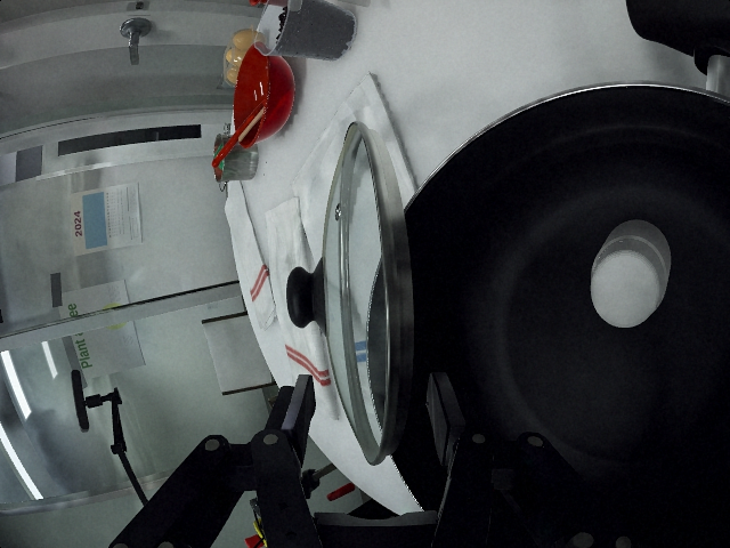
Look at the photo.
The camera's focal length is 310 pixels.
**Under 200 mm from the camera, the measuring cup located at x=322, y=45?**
No.

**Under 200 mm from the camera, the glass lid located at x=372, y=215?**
Yes.

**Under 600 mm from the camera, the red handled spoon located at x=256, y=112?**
Yes.

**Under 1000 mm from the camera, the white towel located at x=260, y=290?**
Yes.

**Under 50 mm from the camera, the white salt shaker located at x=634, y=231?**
No.

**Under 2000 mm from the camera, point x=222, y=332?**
Yes.

